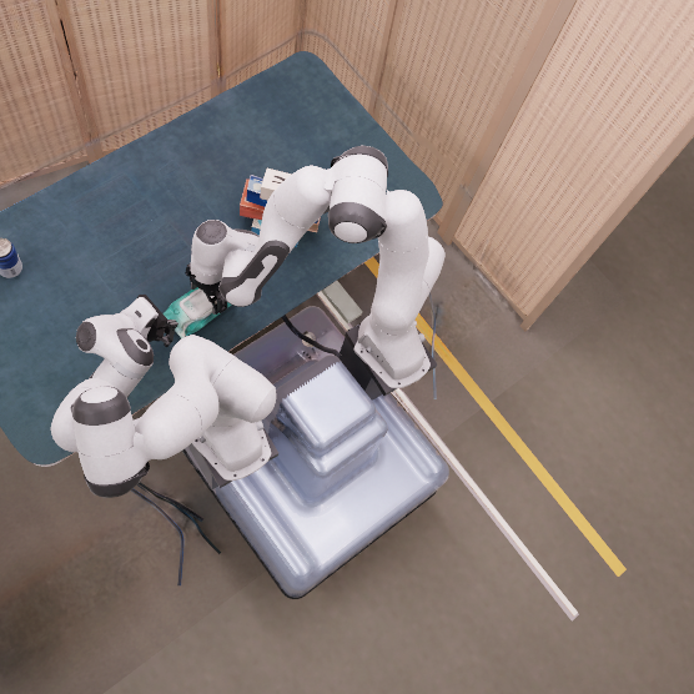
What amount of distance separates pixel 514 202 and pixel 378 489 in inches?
42.63

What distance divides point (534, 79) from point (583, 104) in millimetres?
176

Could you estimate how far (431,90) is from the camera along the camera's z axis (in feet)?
9.383

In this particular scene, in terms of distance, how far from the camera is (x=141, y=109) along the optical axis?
9.986ft

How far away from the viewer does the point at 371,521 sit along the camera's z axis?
8.118 ft

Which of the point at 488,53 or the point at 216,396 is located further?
the point at 488,53

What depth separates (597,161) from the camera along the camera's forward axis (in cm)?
241.8

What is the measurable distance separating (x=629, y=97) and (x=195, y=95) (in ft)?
5.233

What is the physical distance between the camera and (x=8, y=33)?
249.8 cm

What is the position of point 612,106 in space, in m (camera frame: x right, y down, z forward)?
(0.715, -0.648, 2.257)

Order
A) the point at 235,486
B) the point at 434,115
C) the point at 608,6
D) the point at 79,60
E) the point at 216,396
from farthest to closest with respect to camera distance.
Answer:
the point at 434,115 → the point at 79,60 → the point at 235,486 → the point at 608,6 → the point at 216,396

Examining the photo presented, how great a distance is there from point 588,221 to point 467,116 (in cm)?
54.7

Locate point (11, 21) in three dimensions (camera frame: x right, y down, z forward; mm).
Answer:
(-1000, -970, 2468)

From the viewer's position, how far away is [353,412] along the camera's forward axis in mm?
2187

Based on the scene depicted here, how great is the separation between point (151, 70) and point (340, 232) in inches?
61.09

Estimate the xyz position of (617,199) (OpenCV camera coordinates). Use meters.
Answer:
(0.787, -0.431, 2.438)

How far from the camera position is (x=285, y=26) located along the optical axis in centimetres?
324.6

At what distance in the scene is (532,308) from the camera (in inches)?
122.49

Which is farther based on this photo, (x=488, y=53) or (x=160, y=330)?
(x=488, y=53)

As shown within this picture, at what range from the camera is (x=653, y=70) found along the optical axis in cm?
208.6

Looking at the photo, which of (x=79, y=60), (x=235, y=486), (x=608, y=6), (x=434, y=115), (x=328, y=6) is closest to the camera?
(x=608, y=6)

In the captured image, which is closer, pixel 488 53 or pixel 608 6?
pixel 608 6

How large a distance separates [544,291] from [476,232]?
349 millimetres
